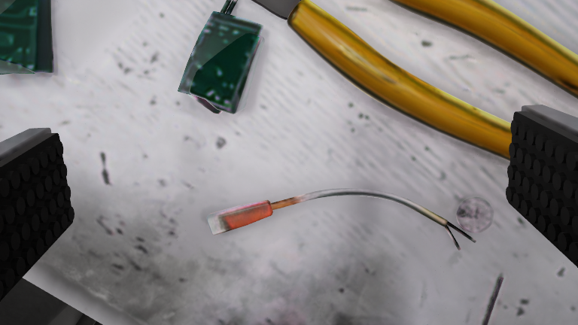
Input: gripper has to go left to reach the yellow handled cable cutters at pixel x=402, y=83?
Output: No
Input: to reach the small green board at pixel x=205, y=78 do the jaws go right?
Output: No
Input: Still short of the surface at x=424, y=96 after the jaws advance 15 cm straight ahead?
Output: No
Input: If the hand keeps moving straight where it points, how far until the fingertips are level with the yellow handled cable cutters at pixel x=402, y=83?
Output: 6.5 cm
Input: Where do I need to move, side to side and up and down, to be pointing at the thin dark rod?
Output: 7.9 cm right / 8.7 cm down
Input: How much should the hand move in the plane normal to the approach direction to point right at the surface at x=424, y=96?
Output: 4.8 cm right / 0.1 cm up
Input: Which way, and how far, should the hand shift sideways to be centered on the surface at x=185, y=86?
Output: 3.5 cm left
